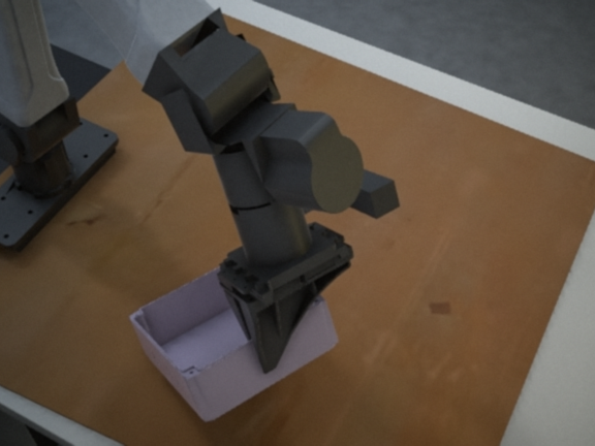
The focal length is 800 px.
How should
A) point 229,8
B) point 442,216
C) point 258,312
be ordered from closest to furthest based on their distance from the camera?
point 258,312 < point 442,216 < point 229,8

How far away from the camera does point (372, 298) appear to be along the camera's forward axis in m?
0.89

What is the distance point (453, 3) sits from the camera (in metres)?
2.41

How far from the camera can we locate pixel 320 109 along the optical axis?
1.06 metres

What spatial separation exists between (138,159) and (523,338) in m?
0.51

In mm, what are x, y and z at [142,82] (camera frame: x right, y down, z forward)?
(-116, -105, 600)

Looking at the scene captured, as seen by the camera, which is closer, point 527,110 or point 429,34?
point 527,110

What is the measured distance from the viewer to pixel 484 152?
1025mm

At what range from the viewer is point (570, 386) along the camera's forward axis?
2.720 ft

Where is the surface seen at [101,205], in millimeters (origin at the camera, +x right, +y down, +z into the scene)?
(-233, -20, 956)

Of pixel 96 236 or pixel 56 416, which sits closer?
pixel 56 416

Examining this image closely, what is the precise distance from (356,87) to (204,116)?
0.55m

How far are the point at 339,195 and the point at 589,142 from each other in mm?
590

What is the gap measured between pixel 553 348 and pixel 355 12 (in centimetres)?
169.5

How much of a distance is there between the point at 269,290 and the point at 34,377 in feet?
1.07

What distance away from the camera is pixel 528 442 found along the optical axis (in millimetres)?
791

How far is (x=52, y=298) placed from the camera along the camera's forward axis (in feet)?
2.87

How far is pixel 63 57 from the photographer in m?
1.26

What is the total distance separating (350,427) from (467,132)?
0.44m

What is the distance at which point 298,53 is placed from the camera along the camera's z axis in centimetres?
113.4

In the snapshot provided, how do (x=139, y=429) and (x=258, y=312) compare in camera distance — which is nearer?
(x=258, y=312)

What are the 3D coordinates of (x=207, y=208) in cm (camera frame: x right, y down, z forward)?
(-10.8, -1.8, 95.8)

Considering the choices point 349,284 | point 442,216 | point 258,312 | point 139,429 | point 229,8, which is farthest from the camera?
point 229,8
